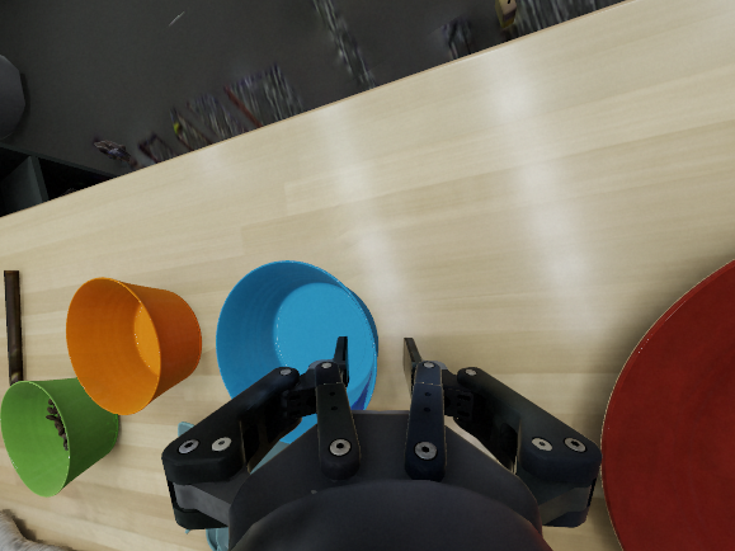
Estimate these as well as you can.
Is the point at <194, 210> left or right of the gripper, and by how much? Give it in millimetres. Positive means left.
166
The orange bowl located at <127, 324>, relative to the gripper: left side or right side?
left
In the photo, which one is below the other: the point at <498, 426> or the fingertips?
the point at <498, 426>
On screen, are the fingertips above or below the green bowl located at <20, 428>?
above
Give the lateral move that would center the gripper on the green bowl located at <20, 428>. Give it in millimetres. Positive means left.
391
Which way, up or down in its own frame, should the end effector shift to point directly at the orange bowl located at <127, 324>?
down
